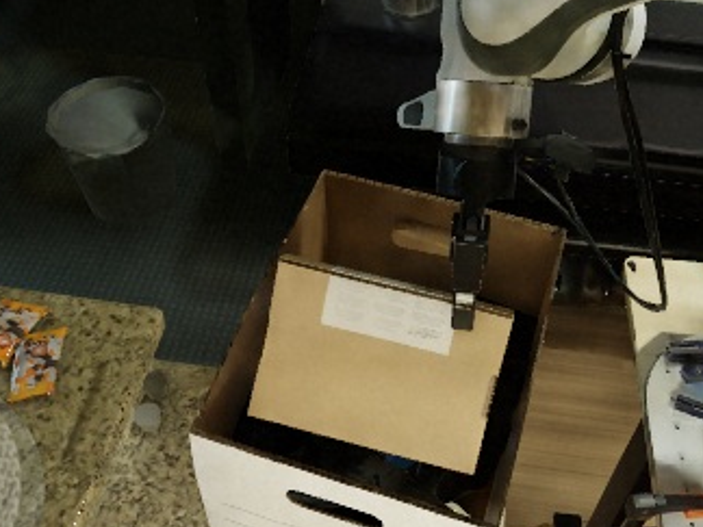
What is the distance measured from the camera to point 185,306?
2250 millimetres

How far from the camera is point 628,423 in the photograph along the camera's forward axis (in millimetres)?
1994

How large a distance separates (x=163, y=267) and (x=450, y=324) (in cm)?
171.7

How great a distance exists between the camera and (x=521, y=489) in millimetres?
1890

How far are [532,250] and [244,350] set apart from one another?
14.74 inches

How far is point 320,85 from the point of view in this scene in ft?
5.50

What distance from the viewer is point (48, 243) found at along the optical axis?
240.6cm

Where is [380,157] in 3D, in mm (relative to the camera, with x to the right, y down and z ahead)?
(62, -220, 1628)

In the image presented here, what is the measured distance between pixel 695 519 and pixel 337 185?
0.58 meters

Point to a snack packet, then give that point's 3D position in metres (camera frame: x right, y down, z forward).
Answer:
(31, 356), at (-0.388, 0.113, 0.987)

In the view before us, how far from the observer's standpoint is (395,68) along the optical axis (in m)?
1.71

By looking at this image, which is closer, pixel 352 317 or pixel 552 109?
pixel 352 317

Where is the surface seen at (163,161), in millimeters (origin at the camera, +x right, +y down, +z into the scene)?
(-548, -301, 2348)

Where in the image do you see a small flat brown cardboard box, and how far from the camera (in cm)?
(402, 389), 76.6 cm

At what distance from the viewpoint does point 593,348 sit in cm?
214.2

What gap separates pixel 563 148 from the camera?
0.66m

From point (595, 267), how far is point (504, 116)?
1709 millimetres
